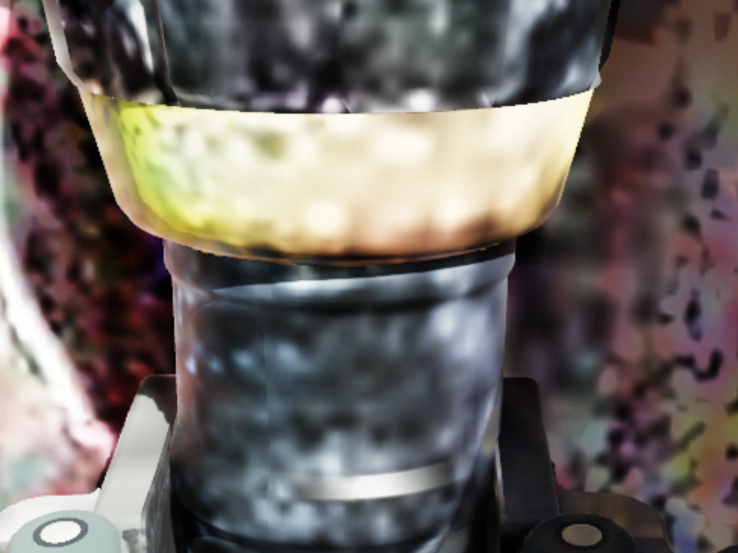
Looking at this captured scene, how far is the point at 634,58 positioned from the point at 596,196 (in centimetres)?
2.1

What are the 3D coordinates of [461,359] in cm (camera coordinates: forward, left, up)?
(15.1, -1.1, -1.0)

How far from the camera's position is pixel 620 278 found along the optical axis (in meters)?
0.191

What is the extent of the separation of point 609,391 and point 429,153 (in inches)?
2.73

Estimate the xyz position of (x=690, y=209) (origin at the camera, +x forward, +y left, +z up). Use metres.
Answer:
(0.193, -0.047, 0.010)

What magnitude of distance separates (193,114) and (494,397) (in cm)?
5.2

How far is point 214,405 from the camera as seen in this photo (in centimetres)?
15.3

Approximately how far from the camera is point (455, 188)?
5.34 inches

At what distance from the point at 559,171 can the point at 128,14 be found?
50 millimetres

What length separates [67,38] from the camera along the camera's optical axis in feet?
0.460

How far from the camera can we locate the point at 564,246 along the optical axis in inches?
7.51

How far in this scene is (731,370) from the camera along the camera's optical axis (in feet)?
0.623

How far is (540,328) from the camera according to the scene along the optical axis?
18.8 cm

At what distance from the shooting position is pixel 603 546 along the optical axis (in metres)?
0.136

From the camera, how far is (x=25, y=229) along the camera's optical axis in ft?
0.609

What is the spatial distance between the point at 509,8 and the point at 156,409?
0.073 metres

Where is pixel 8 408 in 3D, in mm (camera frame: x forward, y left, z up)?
(190, 52, -19)

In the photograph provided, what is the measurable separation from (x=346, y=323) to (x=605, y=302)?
0.059 m
